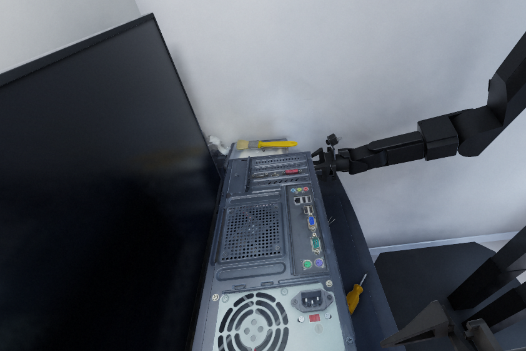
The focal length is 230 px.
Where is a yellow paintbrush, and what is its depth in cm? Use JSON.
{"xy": [240, 145], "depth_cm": 71.6}
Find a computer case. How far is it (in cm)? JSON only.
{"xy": [301, 324], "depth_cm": 25.1}
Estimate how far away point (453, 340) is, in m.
0.245
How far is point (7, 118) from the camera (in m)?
0.178
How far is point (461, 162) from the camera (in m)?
0.930
